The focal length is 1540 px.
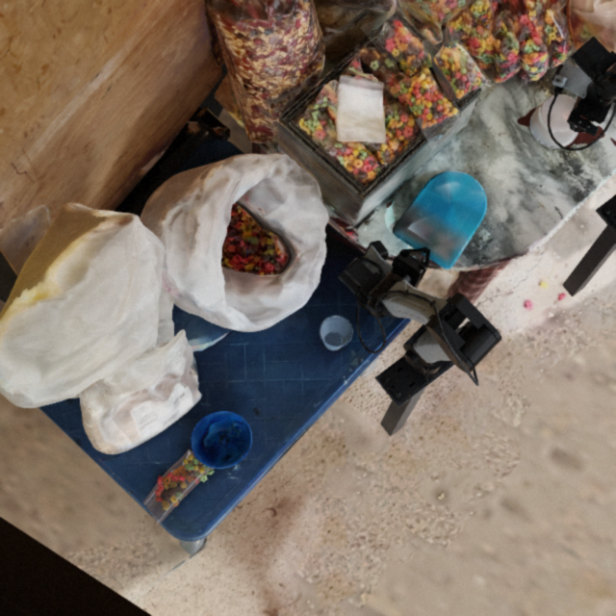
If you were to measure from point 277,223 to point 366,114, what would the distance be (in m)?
0.30

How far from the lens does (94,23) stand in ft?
9.11

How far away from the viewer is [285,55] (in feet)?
10.35

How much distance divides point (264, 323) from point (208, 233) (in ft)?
0.73

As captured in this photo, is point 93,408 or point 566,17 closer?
point 93,408

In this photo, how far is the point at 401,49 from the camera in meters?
3.21

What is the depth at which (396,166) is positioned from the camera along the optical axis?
3.16 metres

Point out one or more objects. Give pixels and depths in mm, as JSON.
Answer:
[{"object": "blue kitchen scale", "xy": [427, 218], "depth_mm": 3311}, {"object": "sealed cereal bag", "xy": [450, 64], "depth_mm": 3181}, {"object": "dark-rimmed box", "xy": [359, 203], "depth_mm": 3178}, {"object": "white sack", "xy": [64, 286], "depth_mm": 2880}]

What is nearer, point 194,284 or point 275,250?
point 194,284

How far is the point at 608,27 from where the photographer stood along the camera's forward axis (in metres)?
3.32

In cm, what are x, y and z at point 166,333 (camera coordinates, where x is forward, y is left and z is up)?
(316.7, 29.2, -5.2)

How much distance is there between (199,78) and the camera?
338.3 centimetres

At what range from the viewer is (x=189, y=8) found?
3092 millimetres

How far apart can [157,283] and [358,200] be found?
45.2 centimetres

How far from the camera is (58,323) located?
2.89m

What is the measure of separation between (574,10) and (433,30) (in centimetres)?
35.4

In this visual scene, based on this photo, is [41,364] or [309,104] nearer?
[41,364]

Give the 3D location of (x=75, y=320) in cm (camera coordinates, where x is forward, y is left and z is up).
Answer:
(290.9, 43.9, -2.3)
